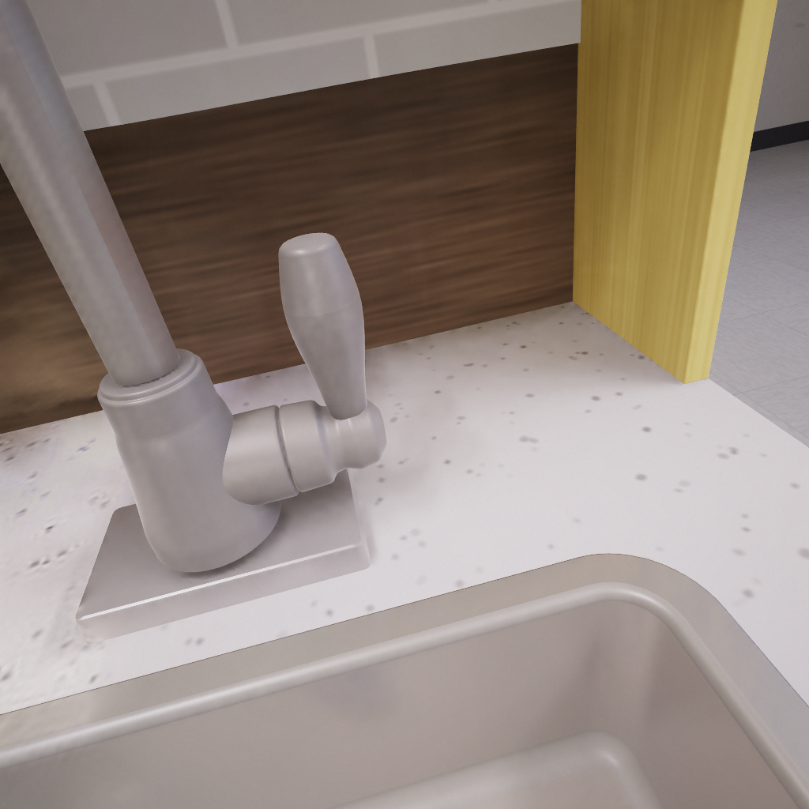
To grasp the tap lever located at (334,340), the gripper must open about 2.1cm.
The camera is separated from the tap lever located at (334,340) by 14.7cm.
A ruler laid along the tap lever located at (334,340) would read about 5.5cm.
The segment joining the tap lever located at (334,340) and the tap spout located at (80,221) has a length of 6.5cm.
